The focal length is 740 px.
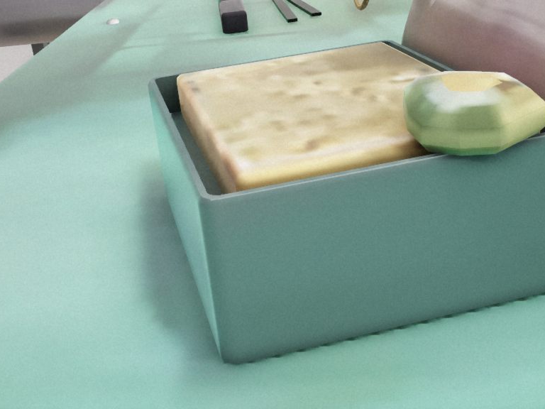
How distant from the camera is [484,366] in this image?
0.12 metres

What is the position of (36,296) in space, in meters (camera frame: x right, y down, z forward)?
(-0.048, 0.019, 0.148)

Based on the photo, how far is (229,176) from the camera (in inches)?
4.73

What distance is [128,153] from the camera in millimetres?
218

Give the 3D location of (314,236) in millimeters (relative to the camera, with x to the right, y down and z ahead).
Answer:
(6, 5, 115)

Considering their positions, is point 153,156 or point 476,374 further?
point 153,156

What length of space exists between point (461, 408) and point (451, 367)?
11 millimetres

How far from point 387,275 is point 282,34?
242 millimetres

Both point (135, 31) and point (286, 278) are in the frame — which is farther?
point (135, 31)

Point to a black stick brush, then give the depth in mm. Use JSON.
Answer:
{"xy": [231, 14], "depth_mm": 351}

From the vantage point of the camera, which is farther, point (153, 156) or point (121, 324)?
point (153, 156)

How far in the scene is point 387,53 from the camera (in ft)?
0.57

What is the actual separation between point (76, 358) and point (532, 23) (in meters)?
0.10

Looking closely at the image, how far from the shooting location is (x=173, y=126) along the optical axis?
0.14 metres

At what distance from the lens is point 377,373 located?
11.5 cm

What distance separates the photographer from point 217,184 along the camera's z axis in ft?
0.45

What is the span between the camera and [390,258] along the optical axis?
12.0 cm

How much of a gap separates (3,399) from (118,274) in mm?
41
